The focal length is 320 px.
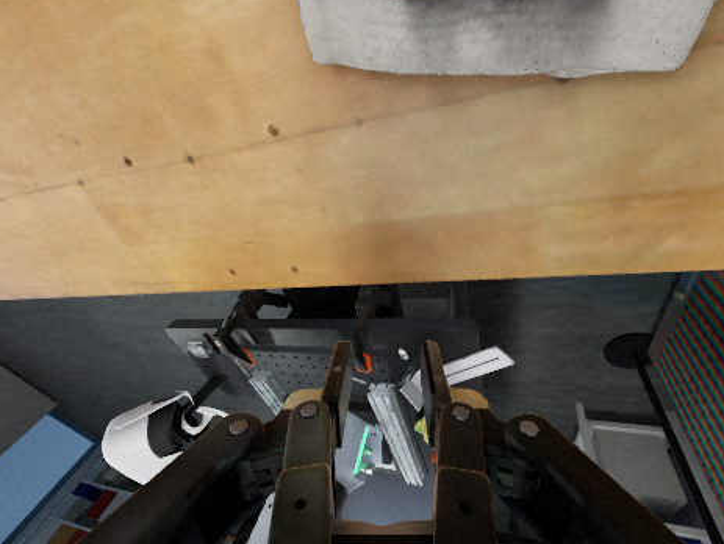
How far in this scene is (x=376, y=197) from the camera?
0.26 meters

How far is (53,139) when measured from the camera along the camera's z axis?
1.077 feet

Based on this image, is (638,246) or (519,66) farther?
(638,246)

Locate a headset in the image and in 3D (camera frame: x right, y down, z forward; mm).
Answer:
(155,447), at (-339, 296, 541)

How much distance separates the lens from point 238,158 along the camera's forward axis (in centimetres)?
27.9

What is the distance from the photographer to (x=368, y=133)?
0.23m

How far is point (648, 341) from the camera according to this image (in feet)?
3.92

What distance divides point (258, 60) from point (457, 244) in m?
0.19

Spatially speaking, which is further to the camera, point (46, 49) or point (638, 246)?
point (46, 49)

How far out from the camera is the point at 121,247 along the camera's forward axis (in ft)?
1.31

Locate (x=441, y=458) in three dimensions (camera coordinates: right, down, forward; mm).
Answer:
(21, 48, 76)

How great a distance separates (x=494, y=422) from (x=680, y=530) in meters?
1.82

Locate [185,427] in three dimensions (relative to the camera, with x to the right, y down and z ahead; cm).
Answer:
(-30.8, 27.9, 57.3)

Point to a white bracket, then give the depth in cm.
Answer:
(454, 369), 45.6 cm

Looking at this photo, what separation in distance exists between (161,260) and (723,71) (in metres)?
0.49

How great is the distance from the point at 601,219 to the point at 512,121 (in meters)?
0.10

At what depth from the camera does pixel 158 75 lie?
0.848ft

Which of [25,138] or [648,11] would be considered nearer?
[648,11]

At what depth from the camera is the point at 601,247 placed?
0.23m
